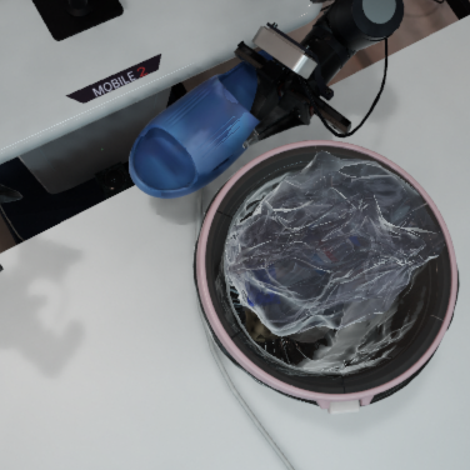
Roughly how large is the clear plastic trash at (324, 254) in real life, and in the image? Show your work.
Actual span ≈ 18.3 cm
Edges: (258, 316), (404, 181)
Apparent span = √((404 − 258)² + (316 − 181)²) = 199 px
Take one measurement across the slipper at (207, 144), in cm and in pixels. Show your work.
Actual span ≈ 9.8 cm
Edges: (175, 101), (225, 169)
Apparent span = √((225 − 175)² + (169 − 101)²) = 84 px
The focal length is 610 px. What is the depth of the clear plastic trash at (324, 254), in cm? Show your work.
Depth = focal length × actual span ÷ apparent span = 610 × 18.3 ÷ 199 = 56.1 cm
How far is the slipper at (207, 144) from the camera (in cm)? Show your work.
Depth = focal length × actual span ÷ apparent span = 610 × 9.8 ÷ 84 = 71.2 cm
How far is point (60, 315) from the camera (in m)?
0.793
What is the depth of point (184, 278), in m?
0.824
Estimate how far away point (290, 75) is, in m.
0.703
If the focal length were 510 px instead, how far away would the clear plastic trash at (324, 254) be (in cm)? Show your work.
Depth = focal length × actual span ÷ apparent span = 510 × 18.3 ÷ 199 = 46.9 cm
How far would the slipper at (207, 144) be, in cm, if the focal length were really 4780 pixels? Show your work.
Depth = focal length × actual span ÷ apparent span = 4780 × 9.8 ÷ 84 = 557.7 cm
